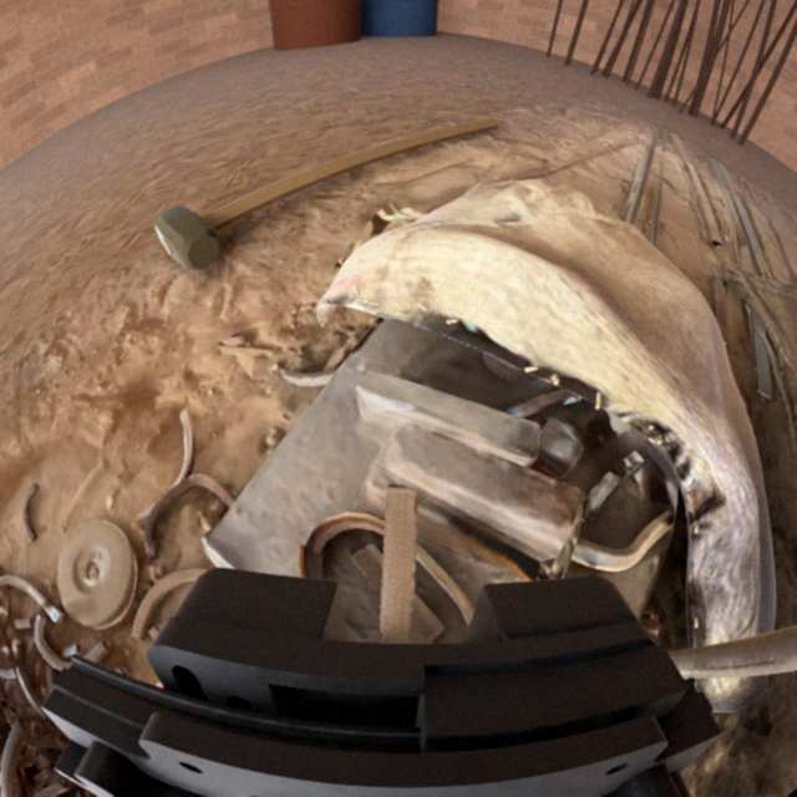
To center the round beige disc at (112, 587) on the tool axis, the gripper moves 0.228 meters to the left and 0.079 meters down.
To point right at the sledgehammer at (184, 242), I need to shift 0.245 meters to the left and 0.202 meters up.
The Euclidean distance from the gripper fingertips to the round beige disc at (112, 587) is 0.254 meters.
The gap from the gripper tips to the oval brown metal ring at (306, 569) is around 0.063 meters.
